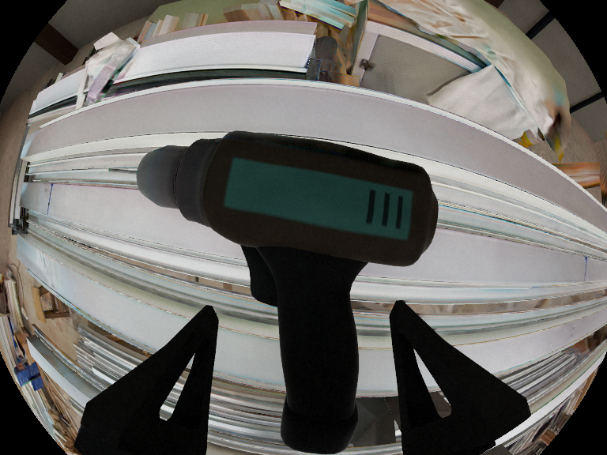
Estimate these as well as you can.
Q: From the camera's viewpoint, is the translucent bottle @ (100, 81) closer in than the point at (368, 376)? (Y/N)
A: N
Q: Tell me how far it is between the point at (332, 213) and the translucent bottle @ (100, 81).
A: 47.2 centimeters
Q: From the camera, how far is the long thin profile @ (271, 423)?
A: 86.7 centimeters
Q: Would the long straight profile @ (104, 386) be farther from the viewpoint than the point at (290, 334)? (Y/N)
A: Y
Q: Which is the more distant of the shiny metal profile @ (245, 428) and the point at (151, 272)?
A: the shiny metal profile @ (245, 428)
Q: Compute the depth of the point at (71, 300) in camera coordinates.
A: 14.3 centimeters
